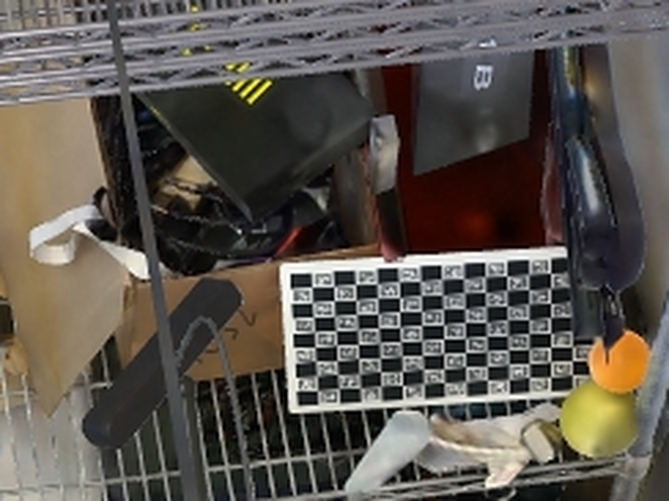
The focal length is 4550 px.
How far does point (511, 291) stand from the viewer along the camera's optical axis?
14.007ft

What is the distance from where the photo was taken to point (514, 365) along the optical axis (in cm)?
434.2

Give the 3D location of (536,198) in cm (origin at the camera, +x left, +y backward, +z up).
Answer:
(-19.3, -435.6, 5.0)

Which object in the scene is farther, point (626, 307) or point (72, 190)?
point (626, 307)

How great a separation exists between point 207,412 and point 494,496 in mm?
397

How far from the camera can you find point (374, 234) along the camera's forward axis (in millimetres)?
4278

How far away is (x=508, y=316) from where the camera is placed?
4293 mm

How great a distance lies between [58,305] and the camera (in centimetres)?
433.4

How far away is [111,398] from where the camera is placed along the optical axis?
143.16 inches

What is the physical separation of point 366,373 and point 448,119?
25.8 centimetres

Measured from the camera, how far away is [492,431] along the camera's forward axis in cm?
438.6

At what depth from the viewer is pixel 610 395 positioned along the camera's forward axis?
433.2cm

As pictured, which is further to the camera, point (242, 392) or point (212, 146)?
point (242, 392)

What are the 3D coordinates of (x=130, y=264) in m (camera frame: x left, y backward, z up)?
(0.190, -4.230, -0.013)

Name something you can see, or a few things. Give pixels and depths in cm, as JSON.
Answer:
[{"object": "pale translucent strip", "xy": [407, 436], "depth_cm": 438.9}, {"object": "checkered calibration board", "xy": [451, 338], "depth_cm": 431.0}]

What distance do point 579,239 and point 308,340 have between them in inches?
11.77

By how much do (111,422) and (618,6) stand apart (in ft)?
1.722
